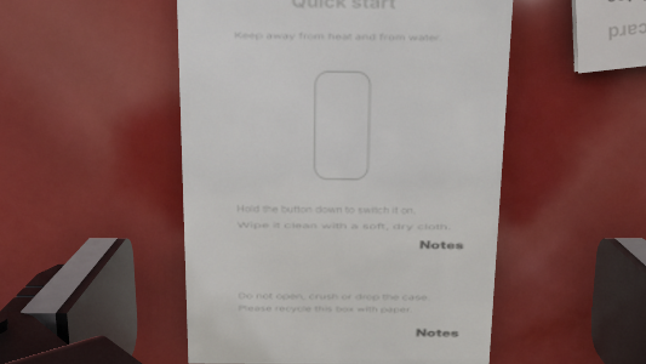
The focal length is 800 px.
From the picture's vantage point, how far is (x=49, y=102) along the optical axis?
17.6cm

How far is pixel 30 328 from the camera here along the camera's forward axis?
103 mm

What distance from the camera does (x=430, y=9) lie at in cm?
16.9

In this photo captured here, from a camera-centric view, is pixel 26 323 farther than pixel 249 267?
No

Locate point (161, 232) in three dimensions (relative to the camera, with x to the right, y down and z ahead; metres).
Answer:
(-0.037, 0.011, 0.183)

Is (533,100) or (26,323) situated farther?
(533,100)

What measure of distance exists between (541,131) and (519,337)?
0.162ft

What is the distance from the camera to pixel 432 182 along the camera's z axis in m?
0.178

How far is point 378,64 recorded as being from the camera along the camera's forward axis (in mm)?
172

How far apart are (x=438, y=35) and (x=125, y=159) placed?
0.242 feet

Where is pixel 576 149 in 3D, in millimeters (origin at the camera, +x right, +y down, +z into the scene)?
(56, -7, 178)

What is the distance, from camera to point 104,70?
174mm

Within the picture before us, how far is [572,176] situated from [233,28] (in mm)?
82

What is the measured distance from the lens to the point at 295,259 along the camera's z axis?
0.598ft

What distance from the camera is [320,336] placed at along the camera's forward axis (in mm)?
187

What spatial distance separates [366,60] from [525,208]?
0.163 ft

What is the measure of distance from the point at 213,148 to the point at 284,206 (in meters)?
0.020

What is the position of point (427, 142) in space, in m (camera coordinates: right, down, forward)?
(0.023, -0.009, 0.176)

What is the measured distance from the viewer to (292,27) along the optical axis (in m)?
0.170

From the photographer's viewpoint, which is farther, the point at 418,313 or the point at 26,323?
the point at 418,313

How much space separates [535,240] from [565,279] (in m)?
0.012
